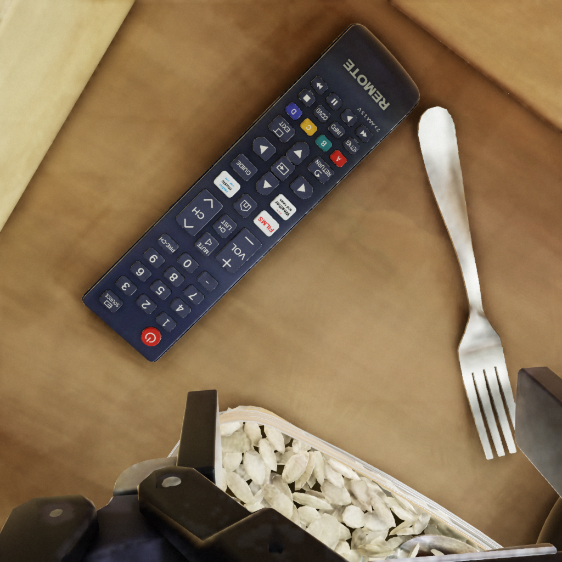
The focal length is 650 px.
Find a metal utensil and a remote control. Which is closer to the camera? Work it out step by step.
Metal utensil: pixel (485, 349), depth ≈ 32.4 cm
Remote control: pixel (330, 144), depth ≈ 27.3 cm
Compare the depths: 27.3 < 32.4
Closer: remote control
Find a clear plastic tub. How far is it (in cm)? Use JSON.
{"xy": [450, 522], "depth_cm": 27.1}
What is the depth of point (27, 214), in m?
0.299
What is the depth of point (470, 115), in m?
0.297
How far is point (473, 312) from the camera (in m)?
0.309
